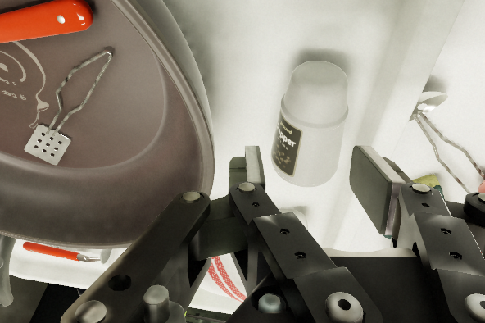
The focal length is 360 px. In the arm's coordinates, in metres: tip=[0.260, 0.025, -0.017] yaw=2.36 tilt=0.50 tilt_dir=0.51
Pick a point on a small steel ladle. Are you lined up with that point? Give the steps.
Small steel ladle: pixel (431, 99)
Going straight down, the gripper lands at: (304, 119)
Error right in the picture ≈ 0.074 m
Error up in the picture ≈ -0.011 m (measured in the arm's xy plane; from this camera angle, the point appears above the landing spot)
Picture right, in the arm's axes = (cos(yaw), sin(yaw)) = (cos(2.36), sin(2.36)) = (-0.710, 0.704)
Picture up, in the arm's axes = (-sin(yaw), cos(yaw)) = (-0.704, -0.710)
Move = error right × picture right + error up × picture up = 0.074 × (-0.710, 0.704) + (-0.011) × (-0.704, -0.710) = (-0.045, 0.060) m
Target = tip + move = (0.260, 0.025) + (-0.045, 0.060) = (0.215, 0.085) m
Distance to move = √((-0.045)² + 0.060²) = 0.075 m
Lined up (within 0.02 m)? 0.075 ≥ 0.02, so no
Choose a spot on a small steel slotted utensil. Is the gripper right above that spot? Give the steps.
Small steel slotted utensil: pixel (43, 146)
Going straight down, the gripper lands at: (304, 119)
Error right in the picture ≈ -0.200 m
Error up in the picture ≈ -0.090 m
Picture right, in the arm's axes = (cos(yaw), sin(yaw)) = (cos(2.36), sin(2.36)) = (-0.710, 0.704)
Picture up, in the arm's axes = (-sin(yaw), cos(yaw)) = (-0.704, -0.710)
Move = error right × picture right + error up × picture up = -0.200 × (-0.710, 0.704) + (-0.090) × (-0.704, -0.710) = (0.205, -0.077) m
Target = tip + move = (0.260, 0.025) + (0.205, -0.077) = (0.465, -0.052) m
Distance to move = √(0.205² + (-0.077)²) = 0.219 m
Lined up (within 0.02 m)? 0.219 ≥ 0.02, so no
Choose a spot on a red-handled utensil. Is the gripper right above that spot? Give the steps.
Red-handled utensil: pixel (71, 11)
Going straight down, the gripper lands at: (304, 119)
Error right in the picture ≈ -0.126 m
Error up in the picture ≈ 0.041 m
Picture right, in the arm's axes = (cos(yaw), sin(yaw)) = (cos(2.36), sin(2.36)) = (-0.710, 0.704)
Picture up, in the arm's axes = (-sin(yaw), cos(yaw)) = (-0.704, -0.710)
Move = error right × picture right + error up × picture up = -0.126 × (-0.710, 0.704) + 0.041 × (-0.704, -0.710) = (0.061, -0.118) m
Target = tip + move = (0.260, 0.025) + (0.061, -0.118) = (0.321, -0.093) m
Distance to move = √(0.061² + (-0.118)²) = 0.133 m
Lined up (within 0.02 m)? 0.133 ≥ 0.02, so no
